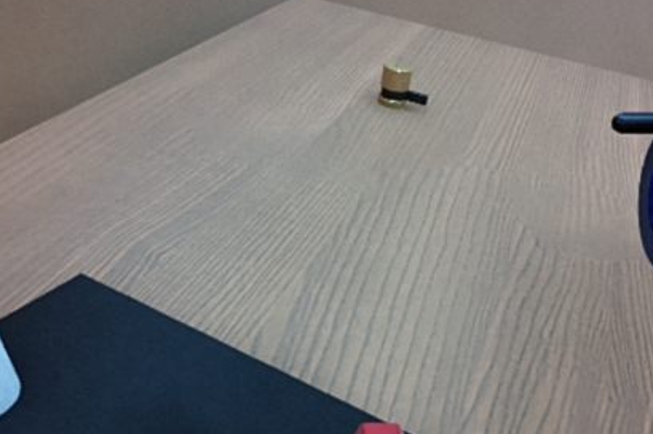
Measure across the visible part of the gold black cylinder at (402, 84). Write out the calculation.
Actual span ~ 4.0 cm
Edge pixels: (402, 65), (402, 108)
Apparent span = 108 - 65 = 43 px
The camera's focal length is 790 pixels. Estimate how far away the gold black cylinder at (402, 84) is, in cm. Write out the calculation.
Distance from the camera = focal length * actual span / apparent span = 790 * 4.0 / 43 = 73.5 cm
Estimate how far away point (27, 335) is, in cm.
37.7
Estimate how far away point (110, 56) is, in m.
0.68
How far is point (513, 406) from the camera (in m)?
0.41
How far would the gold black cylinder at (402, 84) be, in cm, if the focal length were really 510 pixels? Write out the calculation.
Distance from the camera = focal length * actual span / apparent span = 510 * 4.0 / 43 = 47.4 cm
